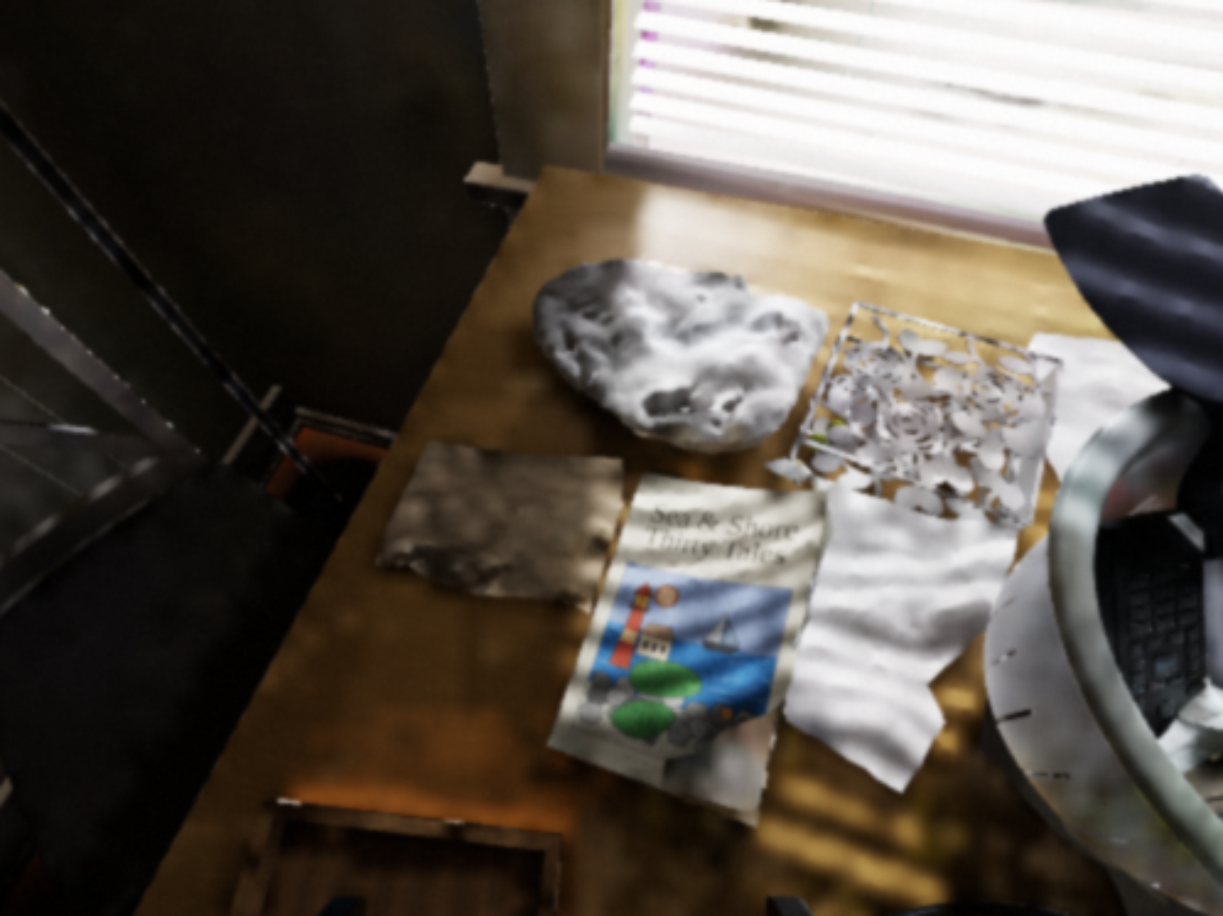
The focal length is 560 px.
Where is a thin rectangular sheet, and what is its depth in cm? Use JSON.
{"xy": [539, 534], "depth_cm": 40.6}
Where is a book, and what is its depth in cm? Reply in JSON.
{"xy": [661, 679], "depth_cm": 33.5}
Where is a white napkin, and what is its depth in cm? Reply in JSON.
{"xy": [868, 580], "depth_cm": 37.8}
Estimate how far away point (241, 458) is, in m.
1.22
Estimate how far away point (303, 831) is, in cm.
32.8
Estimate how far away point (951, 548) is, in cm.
37.9
